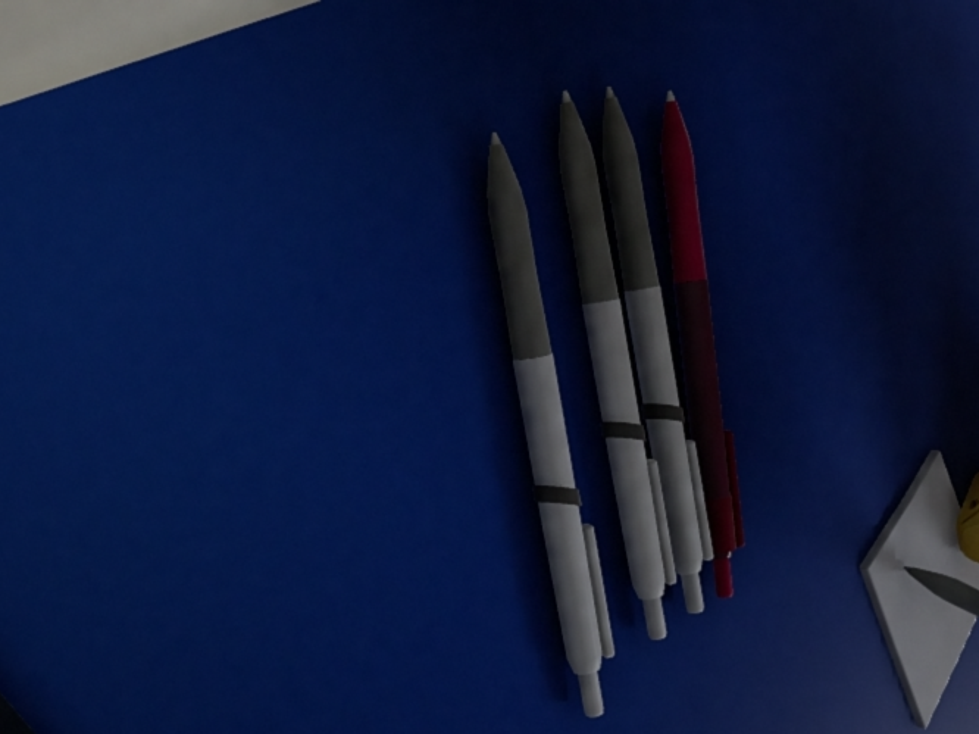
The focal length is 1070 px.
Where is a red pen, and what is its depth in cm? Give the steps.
Position in the image: (703, 425)
Endpoints: (687, 282), (731, 555)
Size in pixels = sqrt((731 - 687)^2 + (555 - 282)^2) = 277 px
Actual size ≈ 8.2 cm
Depth = focal length * actual size / size in pixels = 1070 * 8.2 / 277 = 31.7 cm
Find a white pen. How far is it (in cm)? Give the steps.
Position in the image: (681, 475)
Endpoints: (638, 289), (698, 570)
Size in pixels = sqrt((698 - 638)^2 + (570 - 289)^2) = 287 px
Actual size ≈ 8.2 cm
Depth = focal length * actual size / size in pixels = 1070 * 8.2 / 287 = 30.6 cm
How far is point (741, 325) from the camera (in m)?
0.345
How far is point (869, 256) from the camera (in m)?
0.408
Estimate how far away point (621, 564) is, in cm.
30.0
